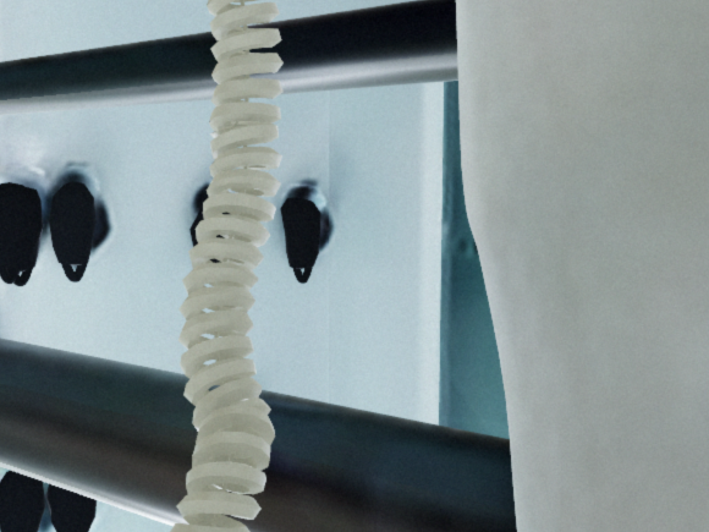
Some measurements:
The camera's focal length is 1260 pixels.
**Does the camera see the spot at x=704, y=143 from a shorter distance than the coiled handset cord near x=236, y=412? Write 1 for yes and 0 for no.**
1

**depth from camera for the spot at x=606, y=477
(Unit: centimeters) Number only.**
17.0

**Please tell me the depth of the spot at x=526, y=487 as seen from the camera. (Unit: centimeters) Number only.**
17.5

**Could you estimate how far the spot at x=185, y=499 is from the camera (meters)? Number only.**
0.207

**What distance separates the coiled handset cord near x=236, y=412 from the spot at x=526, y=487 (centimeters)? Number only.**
5.9

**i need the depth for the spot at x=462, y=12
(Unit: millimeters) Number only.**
195

